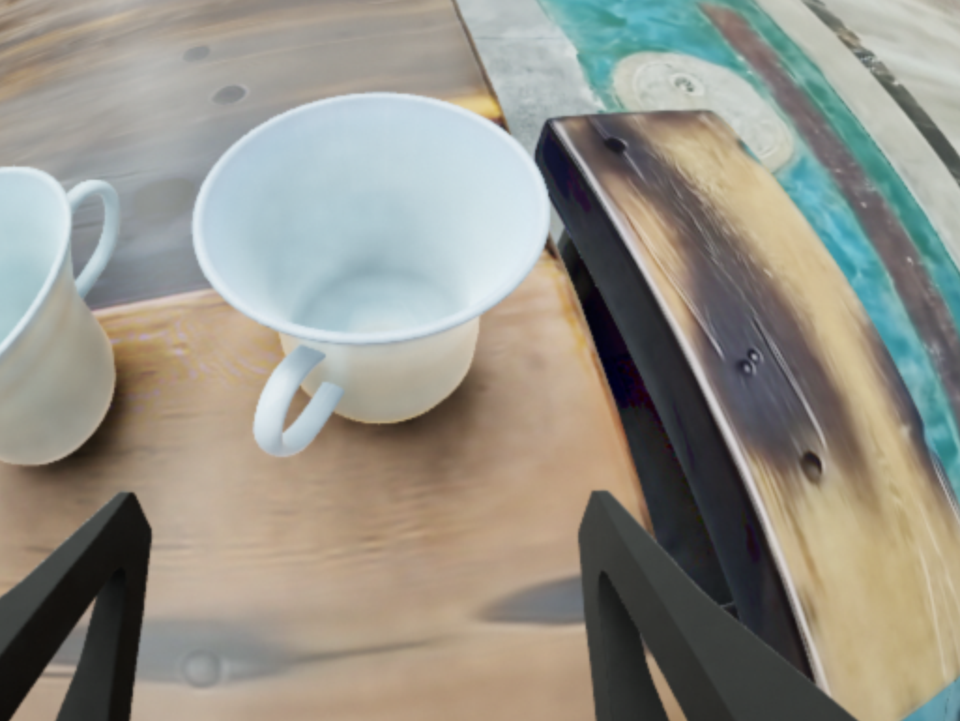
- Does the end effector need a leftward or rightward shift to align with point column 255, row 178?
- I'm going with left.
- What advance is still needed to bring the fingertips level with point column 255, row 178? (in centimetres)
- It's 8.9cm.
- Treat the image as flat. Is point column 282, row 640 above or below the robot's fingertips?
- In the image, point column 282, row 640 is below the robot's fingertips.
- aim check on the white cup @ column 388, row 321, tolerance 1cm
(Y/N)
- N
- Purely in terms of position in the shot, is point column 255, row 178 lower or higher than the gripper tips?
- Point column 255, row 178 is higher in the shot.
